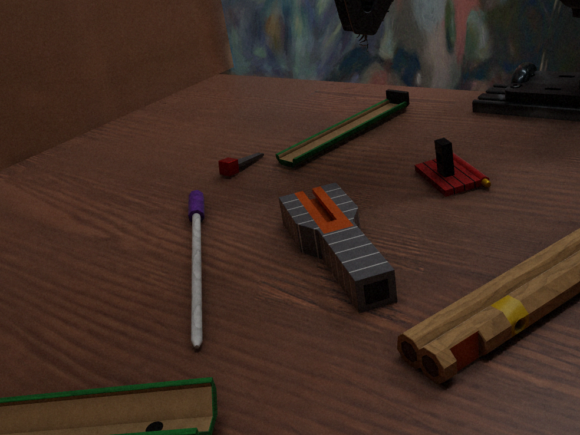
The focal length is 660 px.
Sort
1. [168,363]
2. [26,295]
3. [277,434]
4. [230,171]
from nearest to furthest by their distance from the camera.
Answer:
1. [277,434]
2. [168,363]
3. [26,295]
4. [230,171]

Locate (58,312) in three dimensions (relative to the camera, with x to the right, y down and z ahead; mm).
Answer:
(-163, 67, 463)

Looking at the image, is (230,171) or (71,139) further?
(71,139)

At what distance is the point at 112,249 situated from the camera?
0.535 meters

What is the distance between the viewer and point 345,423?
0.330 meters

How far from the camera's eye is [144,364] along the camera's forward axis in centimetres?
39.7

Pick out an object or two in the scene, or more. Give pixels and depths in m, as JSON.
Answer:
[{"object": "red-headed spike", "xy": [229, 170], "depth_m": 0.625}, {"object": "pole", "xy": [196, 264], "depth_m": 0.475}, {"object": "long shallow trough", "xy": [319, 142], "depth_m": 0.659}, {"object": "wooden log wall", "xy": [469, 318], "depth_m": 0.358}, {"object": "chimney", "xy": [324, 228], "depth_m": 0.461}, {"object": "door", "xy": [439, 170], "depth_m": 0.550}]

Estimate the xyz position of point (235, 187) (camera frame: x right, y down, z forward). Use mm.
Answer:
(-50, -28, 609)

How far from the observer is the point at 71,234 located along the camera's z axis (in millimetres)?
573

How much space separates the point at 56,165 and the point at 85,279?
0.926 ft

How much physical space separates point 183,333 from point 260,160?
275 millimetres

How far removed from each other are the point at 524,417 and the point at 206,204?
34.4 cm

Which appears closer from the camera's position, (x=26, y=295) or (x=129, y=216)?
(x=26, y=295)

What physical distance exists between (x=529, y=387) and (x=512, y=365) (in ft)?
0.057

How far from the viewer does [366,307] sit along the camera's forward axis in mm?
408

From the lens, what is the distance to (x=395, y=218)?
0.509 m

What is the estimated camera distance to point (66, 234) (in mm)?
574

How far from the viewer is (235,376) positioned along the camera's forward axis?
37.4 centimetres
